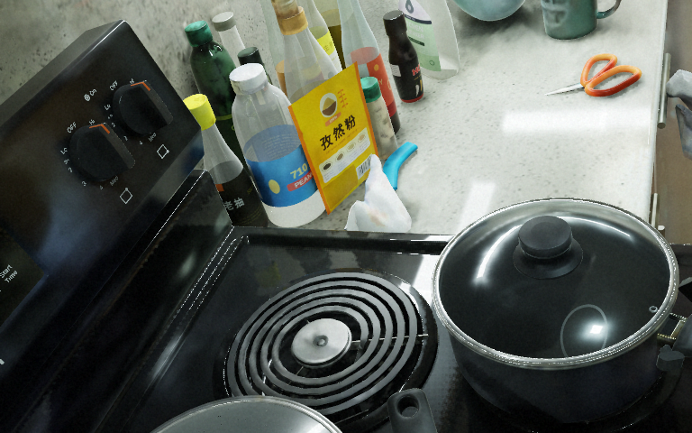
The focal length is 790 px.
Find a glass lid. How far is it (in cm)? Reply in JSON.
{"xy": [501, 266], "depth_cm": 64.1}
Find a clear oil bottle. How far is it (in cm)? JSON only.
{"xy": [274, 170], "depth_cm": 98.2}
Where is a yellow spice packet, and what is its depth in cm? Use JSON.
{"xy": [329, 145], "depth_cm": 100.7}
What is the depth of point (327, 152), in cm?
100.8
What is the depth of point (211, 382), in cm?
78.7
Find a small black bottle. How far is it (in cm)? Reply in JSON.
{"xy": [401, 75], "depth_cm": 117.8}
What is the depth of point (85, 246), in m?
0.72
